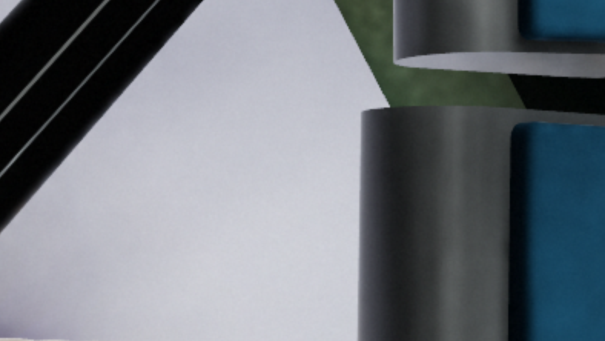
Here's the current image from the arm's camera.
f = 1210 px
**Question:** What's the depth of the spot at 370,323 in this frame?
**Answer:** Approx. 10 centimeters

**Question:** i need the depth for the spot at 56,112
**Answer:** Approx. 10 centimeters

**Question:** Give the depth of the spot at 510,223 relative to the camera.
**Answer:** Approx. 9 centimeters

**Question:** So how far away from us is the spot at 478,275 in this picture?
**Answer:** Approx. 9 centimeters

